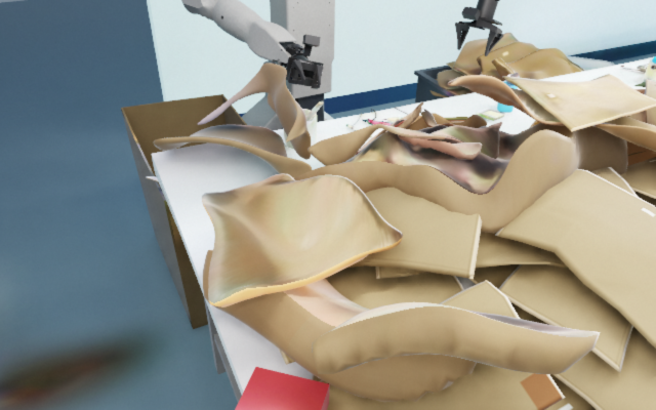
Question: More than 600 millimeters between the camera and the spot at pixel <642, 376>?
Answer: Yes

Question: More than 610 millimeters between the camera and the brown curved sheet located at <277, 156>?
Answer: Yes

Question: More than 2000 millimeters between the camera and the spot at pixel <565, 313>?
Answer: No

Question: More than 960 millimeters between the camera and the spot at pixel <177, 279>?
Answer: Yes

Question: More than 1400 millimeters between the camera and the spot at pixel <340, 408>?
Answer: No

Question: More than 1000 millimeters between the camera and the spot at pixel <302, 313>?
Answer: No

